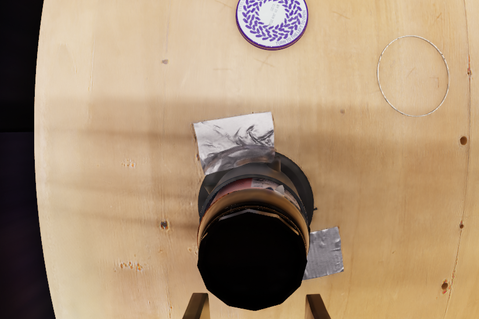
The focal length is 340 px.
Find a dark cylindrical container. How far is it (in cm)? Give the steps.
Position in the image: (246, 264)
Edge pixels: (197, 234), (308, 252)
Span in pixels = √((308 − 197)² + (252 − 234)²) = 112 px
Real span ≈ 6.5 cm
Distance from the camera = focal length × real span ÷ span in pixels = 340 × 6.5 ÷ 112 = 19.7 cm
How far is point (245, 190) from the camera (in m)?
0.21
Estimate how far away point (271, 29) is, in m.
0.30
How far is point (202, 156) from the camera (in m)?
0.31
